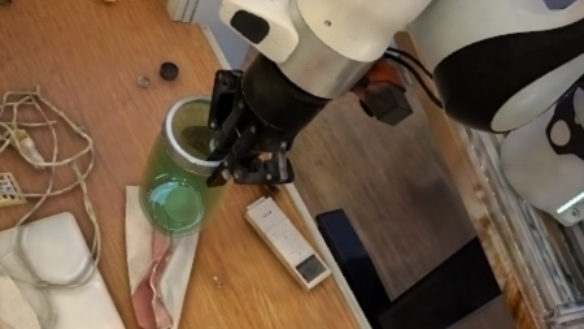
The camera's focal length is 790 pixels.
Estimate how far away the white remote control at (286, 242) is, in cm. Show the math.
Actual span ≈ 13.4 cm
Endpoints: (254, 203), (319, 282)
Span in the image = √((319 − 254)² + (282 − 203)²) = 102 px
Distance from the camera = focal length × actual span ÷ span in the image = 790 × 13.4 ÷ 102 = 103.8 cm
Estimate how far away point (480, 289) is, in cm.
142.8
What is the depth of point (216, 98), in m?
0.758
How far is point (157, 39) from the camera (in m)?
1.102
